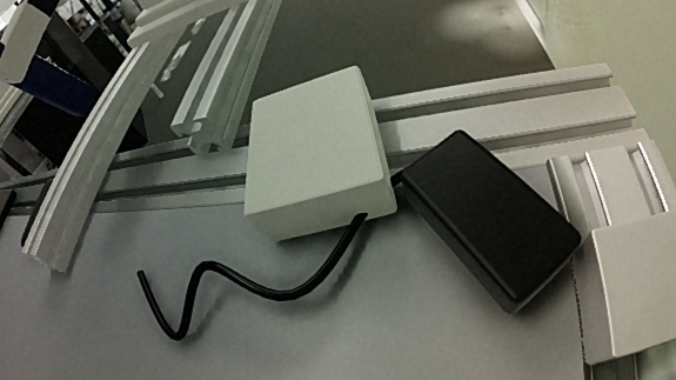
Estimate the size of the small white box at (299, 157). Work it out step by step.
Physical span: about 6.0 cm
Endpoints: (247, 171), (380, 137)
Apparent span = sqrt((380 - 247)^2 + (171 - 137)^2) = 137 px
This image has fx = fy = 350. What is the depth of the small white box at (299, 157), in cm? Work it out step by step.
Distance from the camera = focal length * physical span / apparent span = 350 * 6.0 / 137 = 15.3 cm
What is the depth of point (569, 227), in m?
0.09
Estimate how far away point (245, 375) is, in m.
0.12
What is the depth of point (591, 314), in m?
0.08
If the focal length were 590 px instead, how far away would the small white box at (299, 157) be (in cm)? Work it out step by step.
Distance from the camera = focal length * physical span / apparent span = 590 * 6.0 / 137 = 25.8 cm
